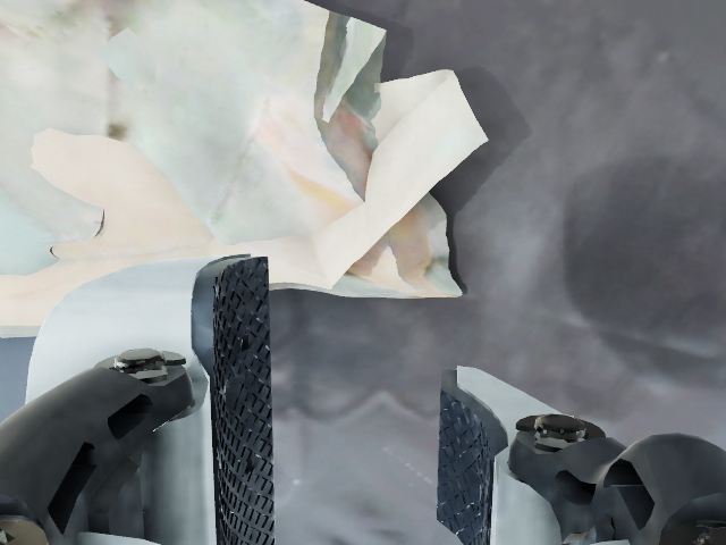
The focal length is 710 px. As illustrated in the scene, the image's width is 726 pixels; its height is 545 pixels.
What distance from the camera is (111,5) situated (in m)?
0.131

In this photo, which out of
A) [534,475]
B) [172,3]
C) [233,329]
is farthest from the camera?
[172,3]

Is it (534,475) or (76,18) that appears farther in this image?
(76,18)

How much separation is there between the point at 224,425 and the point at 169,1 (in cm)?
8.1

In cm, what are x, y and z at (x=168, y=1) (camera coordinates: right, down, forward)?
(-3.5, -4.9, 13.0)

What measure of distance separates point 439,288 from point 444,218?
18 millimetres

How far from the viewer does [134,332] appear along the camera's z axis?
8.0cm

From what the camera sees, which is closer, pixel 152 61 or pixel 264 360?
pixel 264 360

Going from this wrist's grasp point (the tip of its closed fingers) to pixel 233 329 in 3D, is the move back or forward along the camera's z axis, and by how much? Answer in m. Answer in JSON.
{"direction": "back", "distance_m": 0.033}

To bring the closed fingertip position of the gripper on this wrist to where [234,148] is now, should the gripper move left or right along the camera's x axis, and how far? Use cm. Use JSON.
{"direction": "left", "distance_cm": 2.5}

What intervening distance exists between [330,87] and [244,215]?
3.2cm

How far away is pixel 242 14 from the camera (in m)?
0.128

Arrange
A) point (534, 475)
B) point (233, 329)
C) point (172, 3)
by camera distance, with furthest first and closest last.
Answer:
point (172, 3)
point (233, 329)
point (534, 475)

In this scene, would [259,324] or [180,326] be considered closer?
[180,326]

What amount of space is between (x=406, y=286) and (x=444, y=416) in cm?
6.1

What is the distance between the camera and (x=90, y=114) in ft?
0.454

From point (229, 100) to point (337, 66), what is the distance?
0.87 inches

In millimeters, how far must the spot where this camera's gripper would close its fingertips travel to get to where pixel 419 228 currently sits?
47

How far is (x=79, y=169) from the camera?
5.69 inches

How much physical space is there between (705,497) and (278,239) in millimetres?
116

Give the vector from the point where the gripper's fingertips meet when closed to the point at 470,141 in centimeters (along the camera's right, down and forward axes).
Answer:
(2.2, -5.0, 1.3)

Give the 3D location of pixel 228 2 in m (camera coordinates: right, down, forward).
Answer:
(-0.024, -0.048, 0.128)

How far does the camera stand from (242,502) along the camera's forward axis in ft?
0.325

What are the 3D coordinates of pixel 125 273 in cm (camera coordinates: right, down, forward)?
(-2.9, 0.0, 8.8)

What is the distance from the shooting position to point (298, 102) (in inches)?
5.34

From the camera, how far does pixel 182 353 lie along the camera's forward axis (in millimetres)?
80

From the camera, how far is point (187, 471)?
0.071 metres
